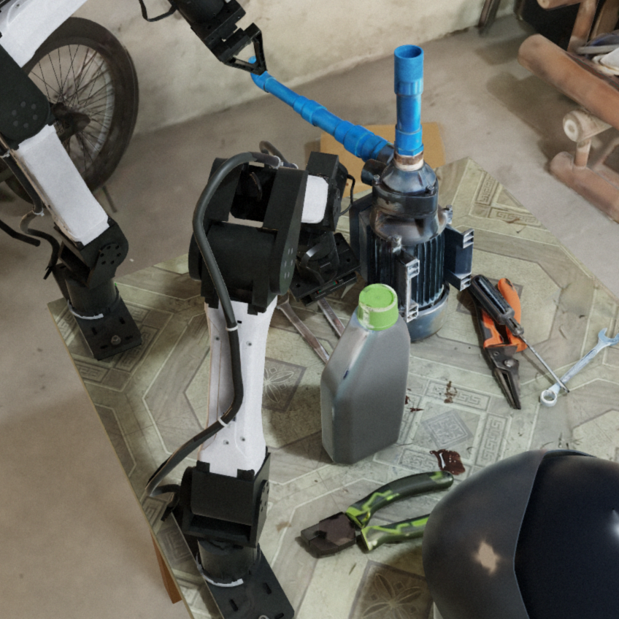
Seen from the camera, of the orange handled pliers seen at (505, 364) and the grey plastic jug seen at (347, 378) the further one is the orange handled pliers.
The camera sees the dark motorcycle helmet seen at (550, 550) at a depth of 33.1 in.
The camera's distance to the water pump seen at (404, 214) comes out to 47.9 in.
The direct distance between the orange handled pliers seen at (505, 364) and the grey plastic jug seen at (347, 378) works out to 11.8 in.
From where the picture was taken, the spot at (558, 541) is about 33.0 in away.
